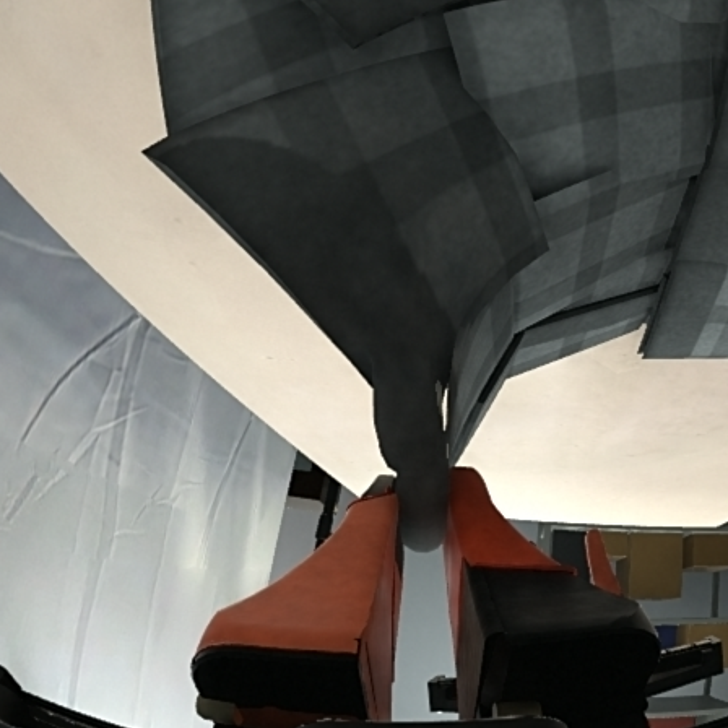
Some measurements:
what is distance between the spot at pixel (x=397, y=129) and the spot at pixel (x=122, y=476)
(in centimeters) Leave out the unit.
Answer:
48.8
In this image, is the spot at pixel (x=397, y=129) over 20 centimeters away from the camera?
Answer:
nope
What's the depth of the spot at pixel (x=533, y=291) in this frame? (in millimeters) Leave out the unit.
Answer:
162
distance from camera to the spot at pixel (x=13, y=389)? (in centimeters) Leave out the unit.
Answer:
33.6
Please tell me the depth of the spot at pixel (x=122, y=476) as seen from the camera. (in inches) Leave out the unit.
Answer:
18.2
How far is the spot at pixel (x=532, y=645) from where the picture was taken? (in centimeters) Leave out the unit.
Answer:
4.5
